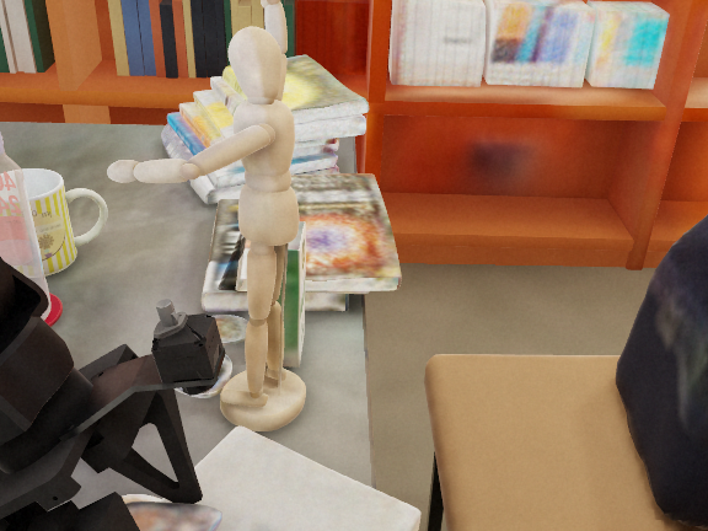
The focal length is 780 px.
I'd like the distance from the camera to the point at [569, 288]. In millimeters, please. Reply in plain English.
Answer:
The point at [569, 288] is at a depth of 2270 millimeters.
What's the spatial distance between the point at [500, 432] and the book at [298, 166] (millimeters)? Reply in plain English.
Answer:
Straight-line distance, the point at [500, 432] to the book at [298, 166]: 467 millimeters.
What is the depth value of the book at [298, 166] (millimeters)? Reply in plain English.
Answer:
The book at [298, 166] appears at a camera distance of 1051 millimeters.
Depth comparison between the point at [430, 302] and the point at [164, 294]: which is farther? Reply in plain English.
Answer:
Of the point at [430, 302] and the point at [164, 294], the camera is farther from the point at [430, 302].
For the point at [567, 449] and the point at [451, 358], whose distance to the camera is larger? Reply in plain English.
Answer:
Of the point at [567, 449] and the point at [451, 358], the more distant from the viewpoint is the point at [451, 358].
